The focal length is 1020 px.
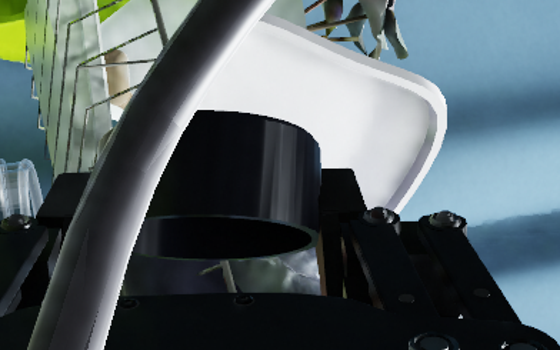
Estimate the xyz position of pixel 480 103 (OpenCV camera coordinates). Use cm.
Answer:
(17.8, -6.4, 91.1)

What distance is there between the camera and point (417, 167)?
0.545m

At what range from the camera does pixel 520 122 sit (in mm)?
907

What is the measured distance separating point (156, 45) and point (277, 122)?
451 mm

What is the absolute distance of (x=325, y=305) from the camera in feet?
0.430

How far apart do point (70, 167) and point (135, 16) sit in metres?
0.101

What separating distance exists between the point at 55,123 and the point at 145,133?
0.607 m

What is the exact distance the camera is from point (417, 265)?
0.158 metres

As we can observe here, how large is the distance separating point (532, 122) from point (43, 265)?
80.1cm

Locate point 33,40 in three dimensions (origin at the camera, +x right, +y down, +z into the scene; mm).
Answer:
(-165, -90, 676)

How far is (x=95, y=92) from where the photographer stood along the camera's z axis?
1.859ft

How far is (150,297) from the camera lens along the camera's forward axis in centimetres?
13.3

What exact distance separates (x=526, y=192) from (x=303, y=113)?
1.419 feet

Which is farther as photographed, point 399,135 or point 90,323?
point 399,135

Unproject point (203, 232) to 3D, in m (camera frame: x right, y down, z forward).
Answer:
(-0.015, 0.011, 0.199)

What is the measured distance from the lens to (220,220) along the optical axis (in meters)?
0.200

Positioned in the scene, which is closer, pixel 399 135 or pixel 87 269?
pixel 87 269

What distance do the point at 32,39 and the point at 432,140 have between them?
0.980ft

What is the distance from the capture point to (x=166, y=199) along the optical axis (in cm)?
16.2

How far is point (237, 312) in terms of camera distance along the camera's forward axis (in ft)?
0.425
